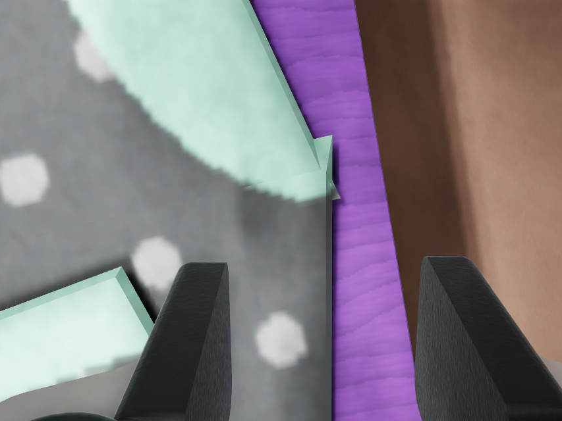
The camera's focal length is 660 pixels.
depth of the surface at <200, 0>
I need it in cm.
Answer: 11.1 centimetres
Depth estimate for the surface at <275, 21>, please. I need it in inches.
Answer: 4.6 inches
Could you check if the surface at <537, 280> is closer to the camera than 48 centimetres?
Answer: yes
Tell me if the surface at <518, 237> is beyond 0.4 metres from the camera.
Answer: no
